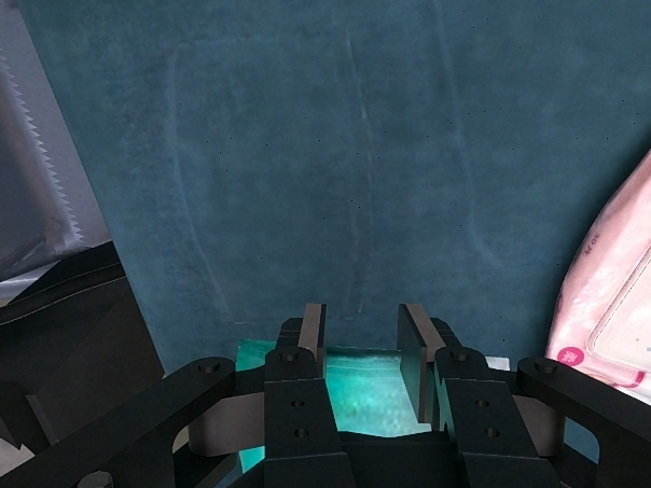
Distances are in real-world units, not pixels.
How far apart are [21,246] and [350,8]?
15.35 inches

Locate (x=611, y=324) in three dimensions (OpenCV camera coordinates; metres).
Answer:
(0.166, 0.047, 0.282)

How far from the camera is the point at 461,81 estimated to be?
0.263 metres

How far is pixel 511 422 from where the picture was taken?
0.083 metres

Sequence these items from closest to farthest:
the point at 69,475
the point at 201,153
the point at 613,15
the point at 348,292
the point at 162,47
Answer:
the point at 69,475 < the point at 613,15 < the point at 162,47 < the point at 201,153 < the point at 348,292

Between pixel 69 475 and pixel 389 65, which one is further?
pixel 389 65

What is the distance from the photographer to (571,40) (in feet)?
0.812

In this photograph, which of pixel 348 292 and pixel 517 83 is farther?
pixel 348 292

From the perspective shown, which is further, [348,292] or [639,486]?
[348,292]

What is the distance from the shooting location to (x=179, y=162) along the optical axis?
30.4cm

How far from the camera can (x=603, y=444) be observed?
3.70 inches

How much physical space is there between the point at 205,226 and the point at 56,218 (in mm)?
273

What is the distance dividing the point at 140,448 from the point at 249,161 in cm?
22.8

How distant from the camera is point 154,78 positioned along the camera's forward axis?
0.281 meters

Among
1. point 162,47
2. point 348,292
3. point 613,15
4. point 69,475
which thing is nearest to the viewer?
point 69,475

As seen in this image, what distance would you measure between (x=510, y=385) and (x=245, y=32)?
0.746 ft

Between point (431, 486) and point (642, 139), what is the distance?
0.864ft

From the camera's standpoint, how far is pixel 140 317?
0.591m

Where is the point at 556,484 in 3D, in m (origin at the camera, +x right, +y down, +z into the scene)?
(0.031, 0.032, 0.065)

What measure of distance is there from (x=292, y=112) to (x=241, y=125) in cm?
3.2

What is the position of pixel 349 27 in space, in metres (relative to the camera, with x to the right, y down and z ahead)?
(0.013, -0.114, 0.257)

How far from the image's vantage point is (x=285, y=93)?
0.277m

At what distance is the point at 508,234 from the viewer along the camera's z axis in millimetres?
300
